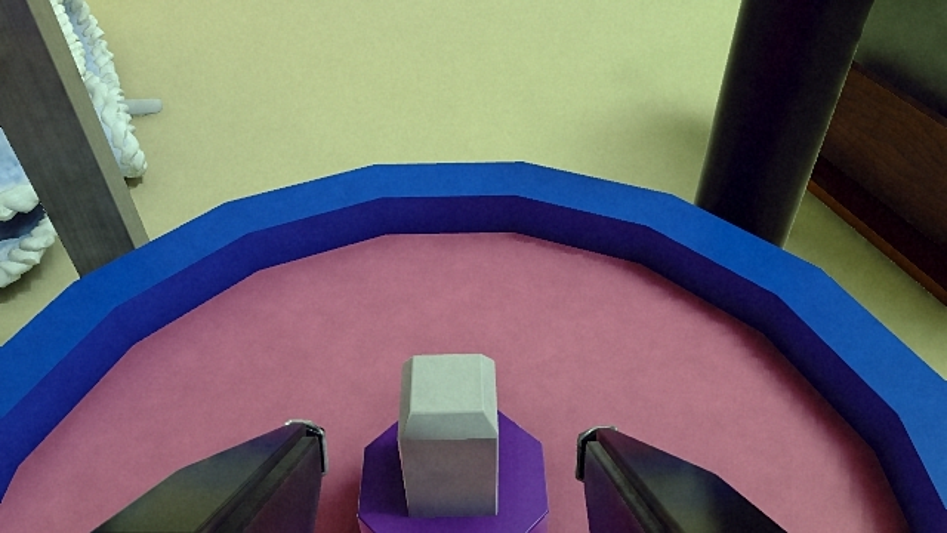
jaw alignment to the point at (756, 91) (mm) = 53 right / 23 up
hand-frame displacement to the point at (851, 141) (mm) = 138 right / 11 down / 211 forward
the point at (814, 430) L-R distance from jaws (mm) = 56 right
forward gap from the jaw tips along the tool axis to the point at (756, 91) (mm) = 81
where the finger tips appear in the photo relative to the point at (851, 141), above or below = below
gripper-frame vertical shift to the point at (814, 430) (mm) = 26 down
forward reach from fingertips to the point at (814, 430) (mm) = 44
